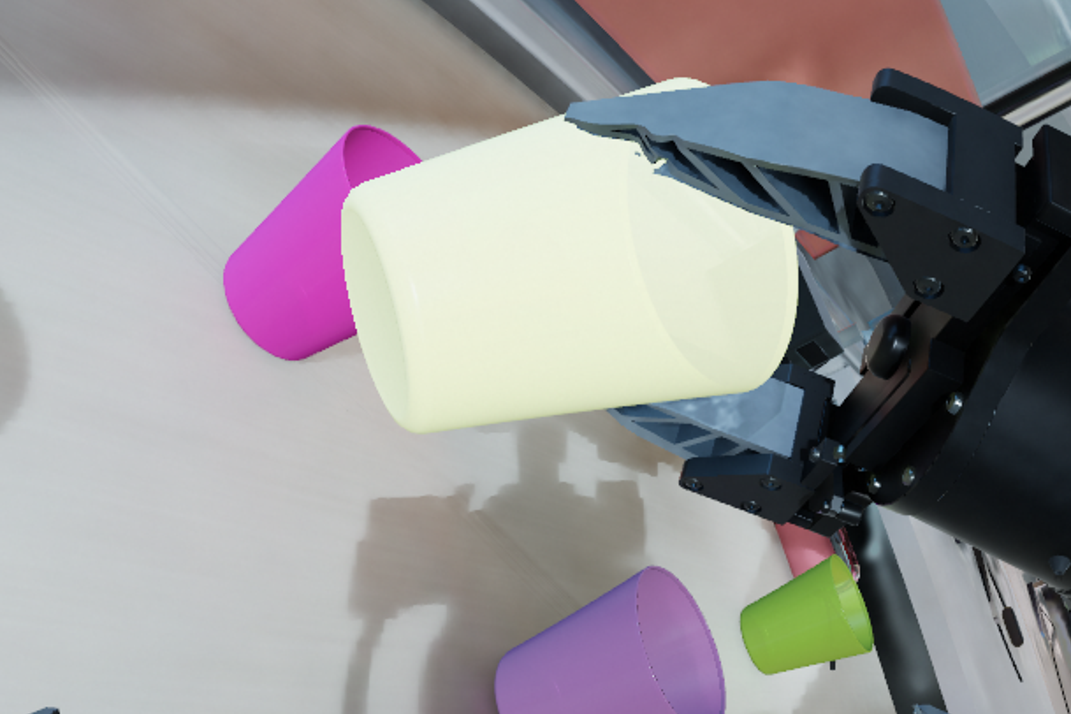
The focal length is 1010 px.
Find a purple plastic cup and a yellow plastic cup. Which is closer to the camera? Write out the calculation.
Purple plastic cup: at (561, 677), depth ≈ 40.9 cm
Yellow plastic cup: at (575, 225), depth ≈ 19.1 cm
Compare the depths: 19.1 < 40.9
Closer to the camera: yellow plastic cup
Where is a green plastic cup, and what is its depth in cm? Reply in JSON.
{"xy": [820, 607], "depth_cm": 67.0}
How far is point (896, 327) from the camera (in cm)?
21.9
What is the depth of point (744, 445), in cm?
25.8
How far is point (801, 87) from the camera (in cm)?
18.4
